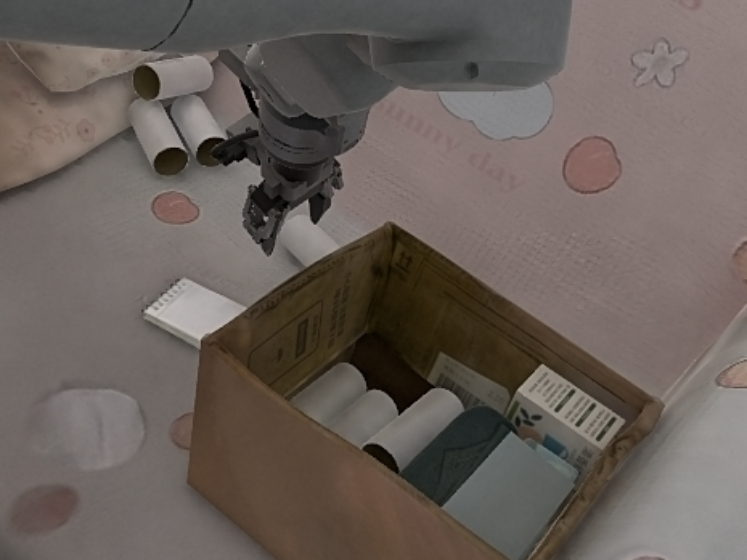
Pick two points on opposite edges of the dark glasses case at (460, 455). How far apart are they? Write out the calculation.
Actual span ≈ 4.4 cm
Endpoints: (440, 433), (475, 470)
Span in the image = √((475 - 440)² + (470 - 433)²) = 51 px
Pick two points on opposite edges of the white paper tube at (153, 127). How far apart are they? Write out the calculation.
Actual span ≈ 10.6 cm
Endpoints: (139, 98), (176, 173)
Span in the image = √((176 - 139)² + (173 - 98)²) = 84 px
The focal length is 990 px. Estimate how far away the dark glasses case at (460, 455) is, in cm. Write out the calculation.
Depth = focal length × actual span / span in the image = 990 × 4.4 / 51 = 85.4 cm
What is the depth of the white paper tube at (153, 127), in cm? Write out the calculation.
Depth = focal length × actual span / span in the image = 990 × 10.6 / 84 = 124.9 cm
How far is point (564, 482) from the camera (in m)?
0.822
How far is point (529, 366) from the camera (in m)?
0.895
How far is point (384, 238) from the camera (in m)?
0.906
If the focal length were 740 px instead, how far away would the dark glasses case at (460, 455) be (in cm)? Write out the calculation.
Depth = focal length × actual span / span in the image = 740 × 4.4 / 51 = 63.8 cm
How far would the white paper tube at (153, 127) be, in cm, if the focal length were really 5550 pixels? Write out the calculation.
Depth = focal length × actual span / span in the image = 5550 × 10.6 / 84 = 700.4 cm
